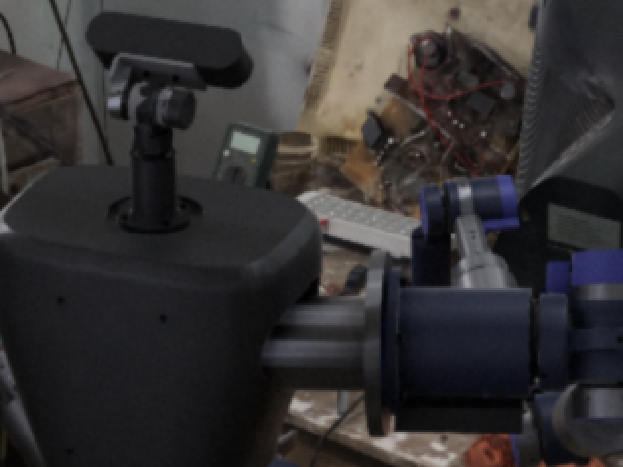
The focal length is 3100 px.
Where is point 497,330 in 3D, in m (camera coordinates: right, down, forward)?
(0.171, 0.089, 2.849)

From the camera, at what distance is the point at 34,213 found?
2922 mm

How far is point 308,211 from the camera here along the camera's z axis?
2.928 meters

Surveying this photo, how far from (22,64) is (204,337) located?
5.449ft

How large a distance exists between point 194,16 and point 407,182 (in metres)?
0.673

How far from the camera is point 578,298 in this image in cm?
286.6

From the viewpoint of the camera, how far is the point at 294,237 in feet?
9.446

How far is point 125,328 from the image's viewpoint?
2.864 meters

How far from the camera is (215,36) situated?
9.393 ft

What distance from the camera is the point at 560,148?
383.5 centimetres

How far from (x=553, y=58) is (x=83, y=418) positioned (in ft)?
3.754

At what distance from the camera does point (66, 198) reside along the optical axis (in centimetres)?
295.1

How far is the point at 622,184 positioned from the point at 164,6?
1517mm

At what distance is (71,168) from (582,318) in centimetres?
52.6

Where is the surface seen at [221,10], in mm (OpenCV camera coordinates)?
(-140, -347, 4838)

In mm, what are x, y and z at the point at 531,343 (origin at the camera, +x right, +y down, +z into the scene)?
(203, 102, 2855)

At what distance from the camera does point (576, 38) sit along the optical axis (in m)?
3.824

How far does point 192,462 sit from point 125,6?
85.50 inches
